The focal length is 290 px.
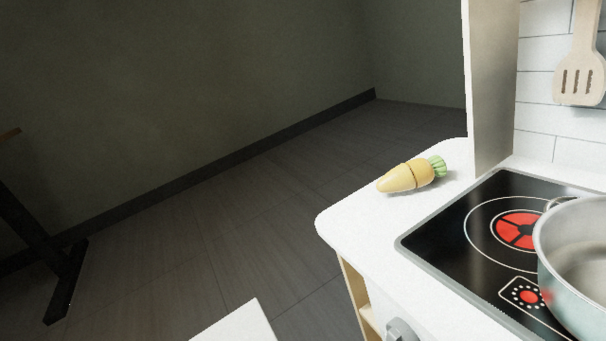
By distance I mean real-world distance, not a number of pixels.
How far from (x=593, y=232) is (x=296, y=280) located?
91.7 centimetres

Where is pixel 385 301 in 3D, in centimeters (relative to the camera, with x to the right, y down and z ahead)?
(8.9, 14.1, 31.5)

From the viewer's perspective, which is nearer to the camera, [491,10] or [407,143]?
[491,10]

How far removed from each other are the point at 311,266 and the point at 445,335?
894 mm

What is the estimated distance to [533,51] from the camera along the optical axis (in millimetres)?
325

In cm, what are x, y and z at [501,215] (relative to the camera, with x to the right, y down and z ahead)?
(20.8, 4.7, 30.7)

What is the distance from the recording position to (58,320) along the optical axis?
1237mm

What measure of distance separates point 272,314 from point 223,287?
26.6cm

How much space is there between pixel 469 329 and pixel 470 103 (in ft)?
0.759

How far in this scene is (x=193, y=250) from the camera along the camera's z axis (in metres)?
1.395

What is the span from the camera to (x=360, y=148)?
1.825 meters

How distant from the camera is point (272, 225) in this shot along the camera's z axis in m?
1.383

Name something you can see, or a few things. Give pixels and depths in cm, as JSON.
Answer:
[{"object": "toy carrot", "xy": [395, 176], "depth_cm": 38.0}, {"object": "wooden slotted spatula", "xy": [584, 51], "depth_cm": 27.0}]

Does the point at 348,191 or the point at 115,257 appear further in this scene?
the point at 115,257

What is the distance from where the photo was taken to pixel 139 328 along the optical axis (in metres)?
1.071

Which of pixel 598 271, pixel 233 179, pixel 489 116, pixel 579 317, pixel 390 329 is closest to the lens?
pixel 579 317

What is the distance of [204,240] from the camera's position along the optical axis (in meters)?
1.444

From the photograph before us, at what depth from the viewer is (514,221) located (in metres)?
0.296
